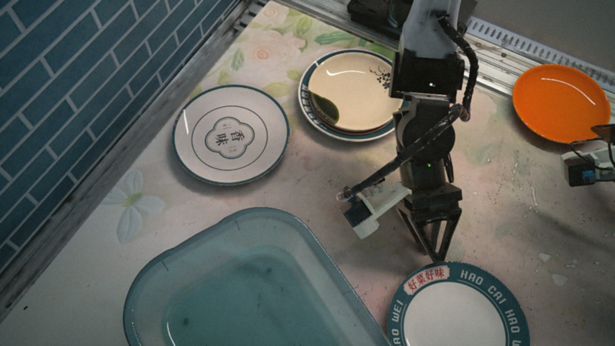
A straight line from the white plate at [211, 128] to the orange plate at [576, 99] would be 59.1 centimetres long.
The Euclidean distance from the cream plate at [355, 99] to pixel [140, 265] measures 41.3 centimetres.
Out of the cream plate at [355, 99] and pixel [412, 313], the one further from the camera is the cream plate at [355, 99].
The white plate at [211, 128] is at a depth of 84.0 centimetres.
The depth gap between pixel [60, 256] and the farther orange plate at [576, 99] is 12.1 centimetres.
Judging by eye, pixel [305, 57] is 91.4 centimetres from the camera.
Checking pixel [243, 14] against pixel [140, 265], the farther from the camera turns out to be pixel [243, 14].
